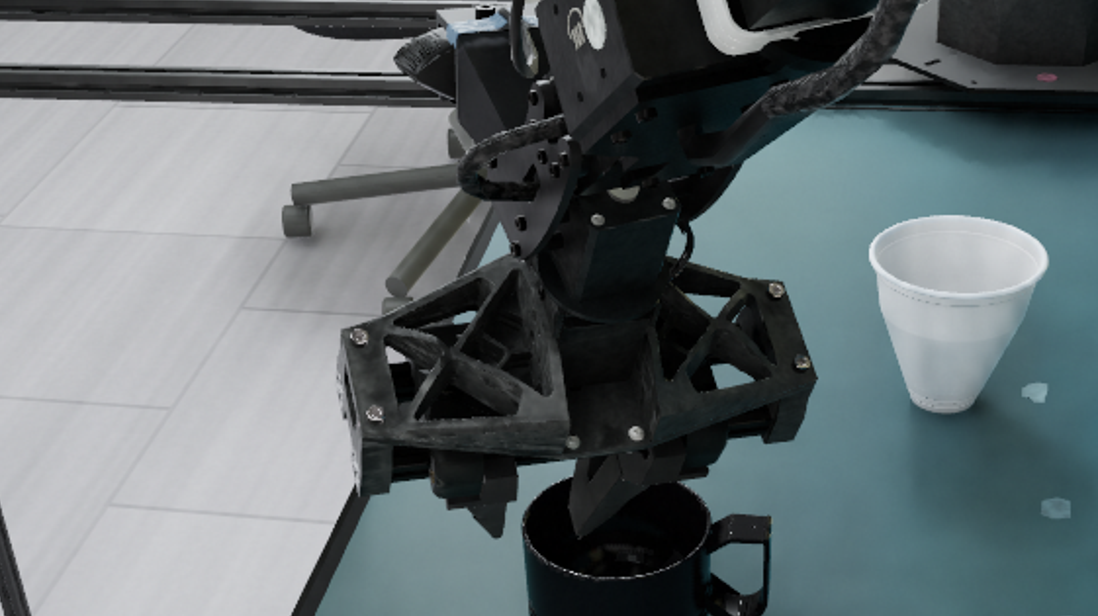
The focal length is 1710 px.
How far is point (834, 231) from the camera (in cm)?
99.2
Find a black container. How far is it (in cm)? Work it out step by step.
Location: (662, 593)
Edges: (526, 590), (768, 590)
Size in pixels = 768 - 526 = 242 px
True size ≈ 9.7 cm
Distance from the camera = focal length · true size / size in pixels = 1710 · 9.7 / 242 = 68.5 cm
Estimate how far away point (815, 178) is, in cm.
105.1
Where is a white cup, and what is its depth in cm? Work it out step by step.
Location: (922, 266)
Edges: (949, 215), (986, 379)
Size in pixels = √((986 - 949)² + (379 - 215)²) = 168 px
True size ≈ 8.3 cm
Distance from the camera = focal length · true size / size in pixels = 1710 · 8.3 / 168 = 84.5 cm
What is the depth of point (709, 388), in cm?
56.5
